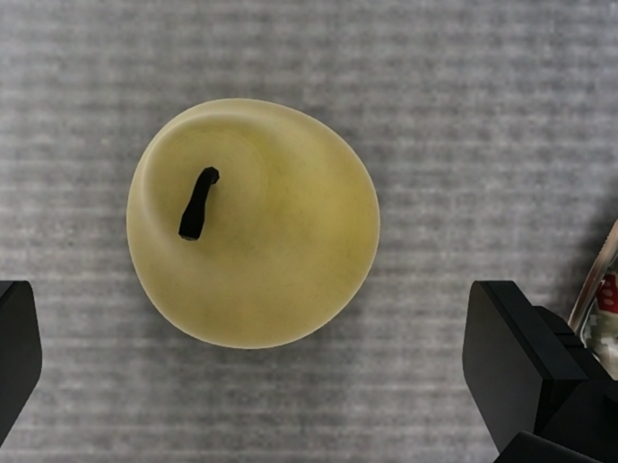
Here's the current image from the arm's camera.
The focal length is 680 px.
> Suppose you drive the end effector forward by 50mm. Would you still come up short of the surface at (465, 240)? (yes/no)
yes
> How far does the arm still need to advance before the fingertips are even with the yellow fruit? Reply in plain English.
About 16mm.
> lateral offset of the yellow fruit from the gripper fingers? Reply in plain English.
About 5mm left.
> What is the Euclidean distance from the gripper fingertips to the surface at (535, 136)? Reply in plain English.
Roughly 148mm.
> How far do I need to slide sideways to line up with the surface at (290, 352)? Reply in plain English.
10mm right or so.
